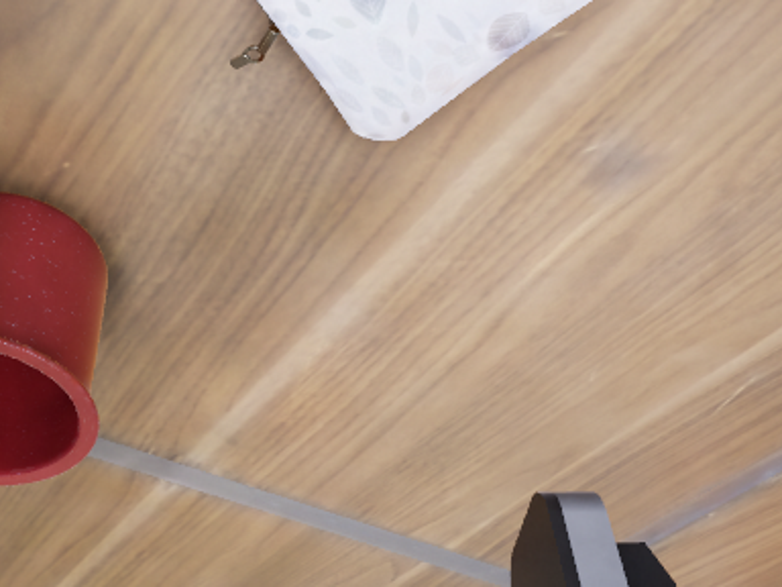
* **side shift to align with the red cup located at (17, 410) (centimeters; positive means right):** -9.7
* **fingertips to the red cup located at (17, 410) along approach axis (centimeters):** 17.3
* **required lateral move for the surface at (404, 355):** right
* **fingertips → the surface at (302, 45) (centimeters):** 21.8
* **measured fingertip distance to the surface at (381, 29) (centimeters):** 21.7
* **axial distance tip to the surface at (404, 355) (centimeters):** 22.2
